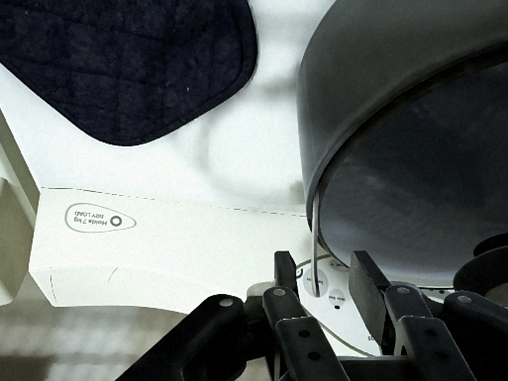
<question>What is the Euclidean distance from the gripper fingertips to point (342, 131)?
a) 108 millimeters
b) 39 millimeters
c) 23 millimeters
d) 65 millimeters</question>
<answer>d) 65 millimeters</answer>
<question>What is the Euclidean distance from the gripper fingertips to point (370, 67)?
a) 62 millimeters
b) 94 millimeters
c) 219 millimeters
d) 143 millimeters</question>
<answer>b) 94 millimeters</answer>
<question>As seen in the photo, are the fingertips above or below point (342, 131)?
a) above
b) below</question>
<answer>b) below</answer>
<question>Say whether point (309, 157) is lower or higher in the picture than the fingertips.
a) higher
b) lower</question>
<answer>a) higher</answer>
